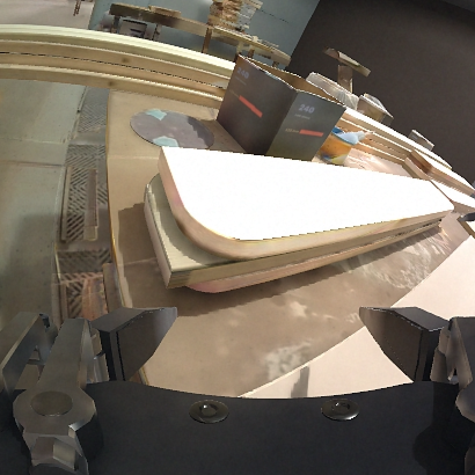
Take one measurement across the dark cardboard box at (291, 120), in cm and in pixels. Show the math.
Real size ≈ 17.5 cm
Edge pixels: (223, 97), (329, 134)
Size in the image = √((329 - 223)² + (134 - 97)²) = 112 px
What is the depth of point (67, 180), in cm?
108.3
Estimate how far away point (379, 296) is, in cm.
25.2
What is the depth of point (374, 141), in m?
0.708
